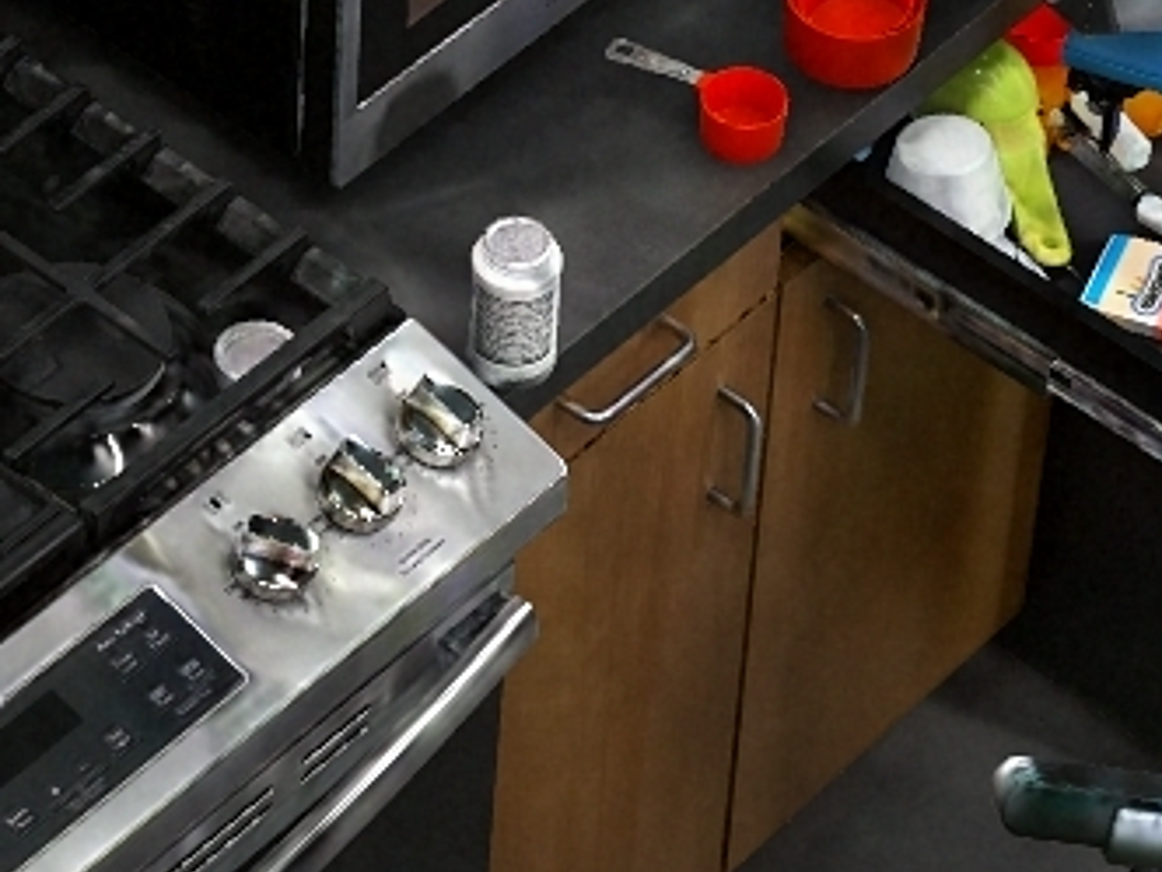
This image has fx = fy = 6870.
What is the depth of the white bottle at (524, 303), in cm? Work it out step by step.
Real size ≈ 5.1 cm
Edge pixels: (469, 299), (555, 306)
Size in the image = √((555 - 469)² + (306 - 299)²) = 86 px
Distance = focal length × real size / size in the image = 6870 × 5.1 / 86 = 407.4 cm
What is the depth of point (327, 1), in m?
4.04
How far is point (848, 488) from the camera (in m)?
4.65
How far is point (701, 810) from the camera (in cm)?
473.1
